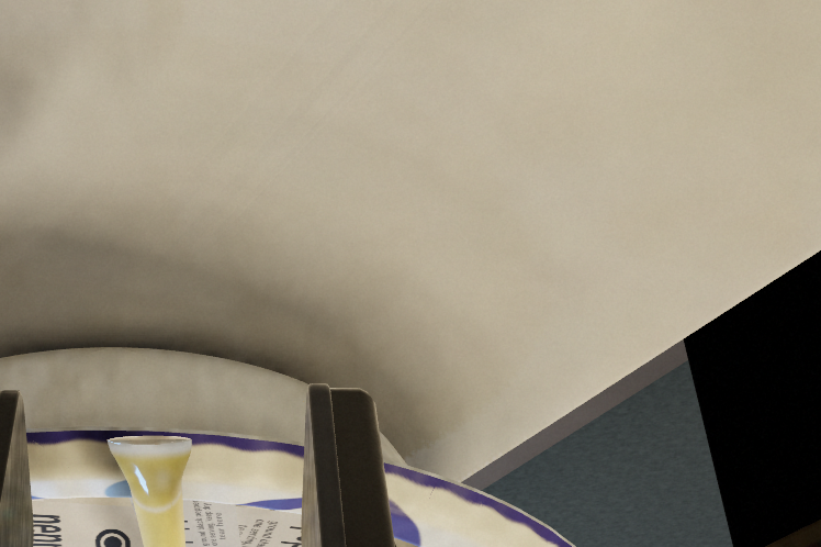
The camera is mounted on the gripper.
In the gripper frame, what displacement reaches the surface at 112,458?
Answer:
0.3 inches to the left, 0.7 inches down and 0.8 inches forward
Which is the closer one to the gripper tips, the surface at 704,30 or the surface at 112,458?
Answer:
the surface at 112,458
